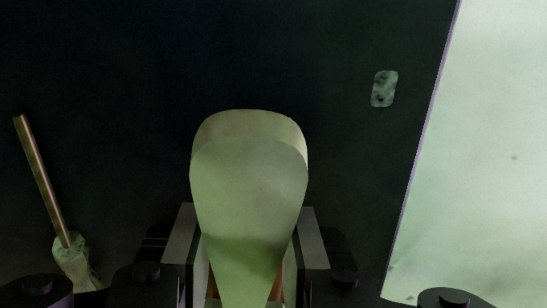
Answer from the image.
Distance the end effector must still advance to come level with the small pale handled screwdriver @ (64, 255)?

around 0.030 meters

Hey, is the hand aimed at the small pale handled screwdriver @ (64, 255) to within about 0.023 meters? (yes/no)

no

